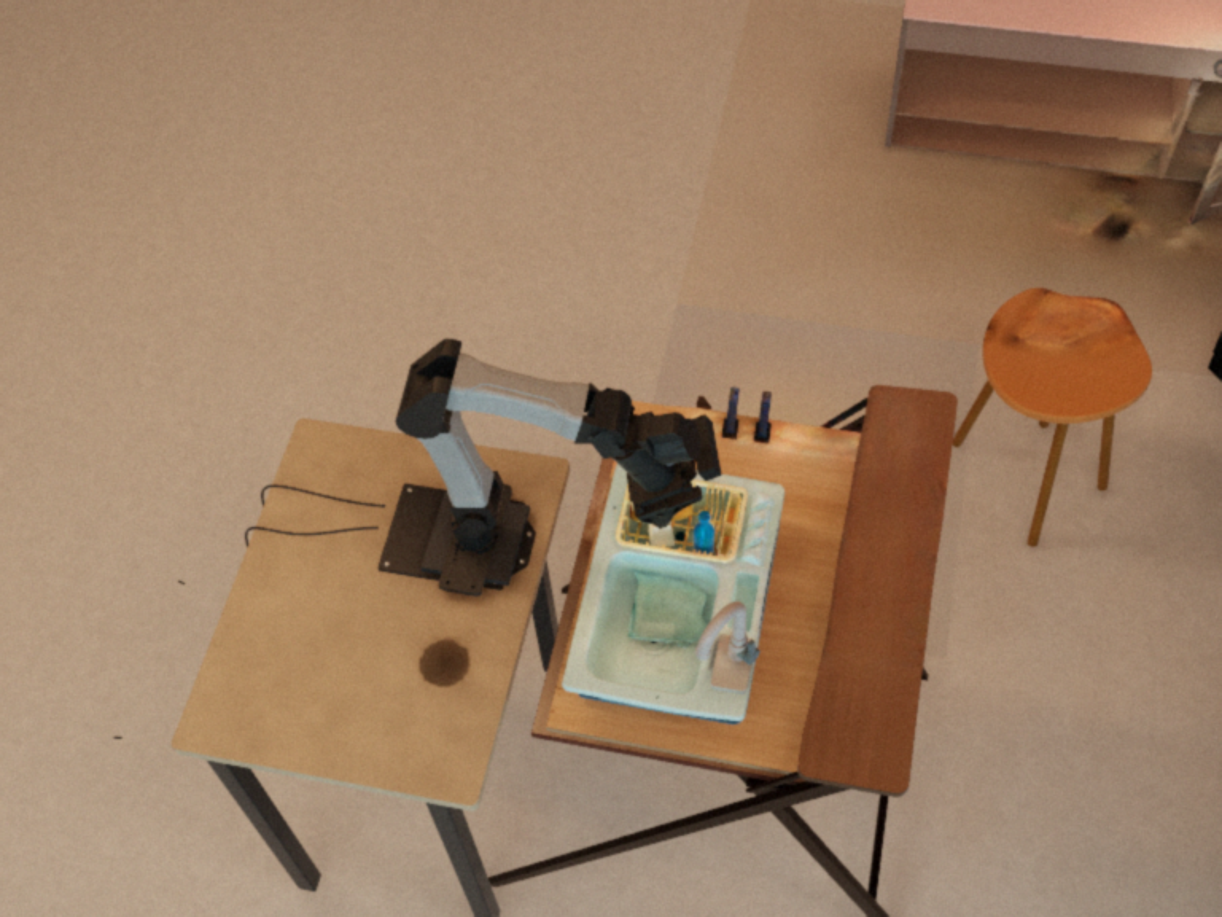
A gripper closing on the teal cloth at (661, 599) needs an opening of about 0.10 meters.
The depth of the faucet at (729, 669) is 2.13 meters.
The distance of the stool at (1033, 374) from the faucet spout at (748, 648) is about 1.06 meters.
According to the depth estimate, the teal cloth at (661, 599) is 2.26 meters from the camera.
